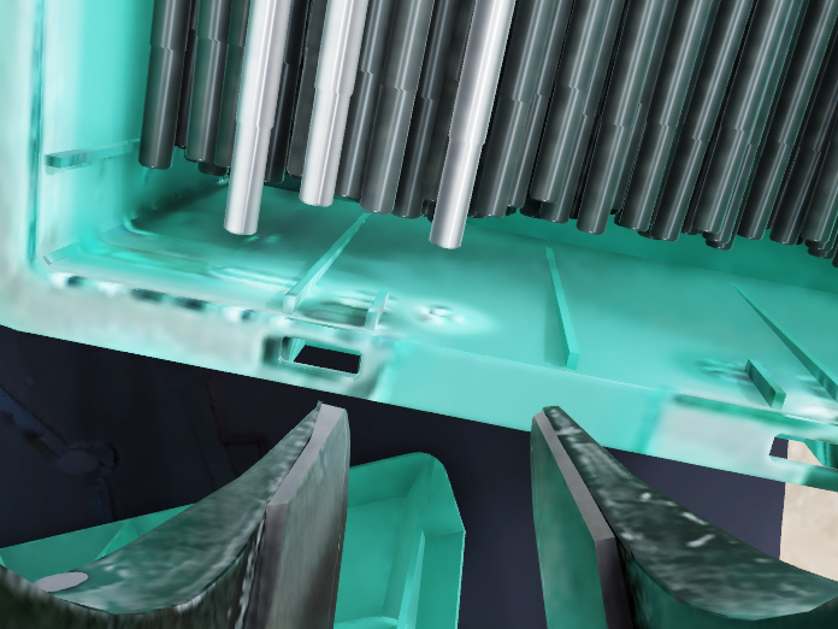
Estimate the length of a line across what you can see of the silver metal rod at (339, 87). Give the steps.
Actual size ≈ 1.0 cm
Edge pixels: (314, 83), (353, 90)
Size in the image = √((353 − 314)² + (90 − 83)²) = 40 px
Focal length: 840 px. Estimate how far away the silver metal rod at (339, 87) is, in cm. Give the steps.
Distance = focal length × actual size / size in the image = 840 × 1.0 / 40 = 21.0 cm
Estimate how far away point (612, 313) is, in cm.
26.4
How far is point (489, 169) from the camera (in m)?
0.251
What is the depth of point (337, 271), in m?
0.256
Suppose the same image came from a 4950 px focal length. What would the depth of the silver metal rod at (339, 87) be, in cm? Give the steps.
Distance = focal length × actual size / size in the image = 4950 × 1.0 / 40 = 123.8 cm
